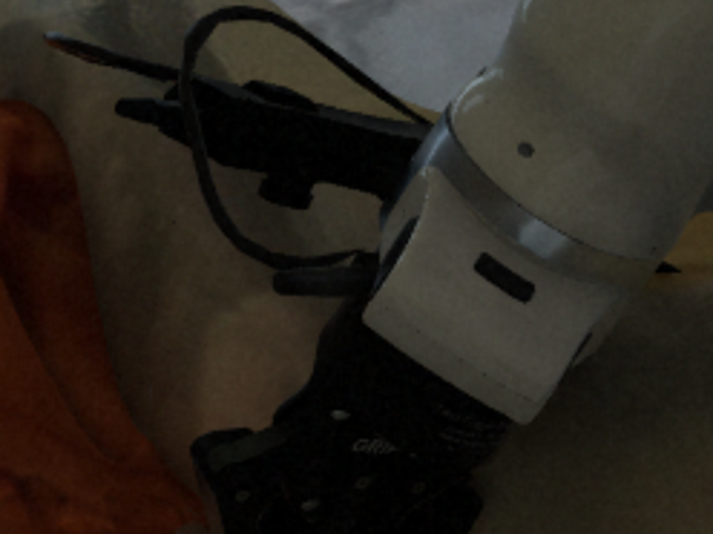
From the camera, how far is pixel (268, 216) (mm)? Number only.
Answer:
1160
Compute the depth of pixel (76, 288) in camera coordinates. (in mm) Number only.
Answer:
1217
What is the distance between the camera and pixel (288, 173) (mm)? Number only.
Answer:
996
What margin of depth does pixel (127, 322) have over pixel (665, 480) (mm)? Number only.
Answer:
194
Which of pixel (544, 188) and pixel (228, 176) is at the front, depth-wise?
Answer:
pixel (544, 188)
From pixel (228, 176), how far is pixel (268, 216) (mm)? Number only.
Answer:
27
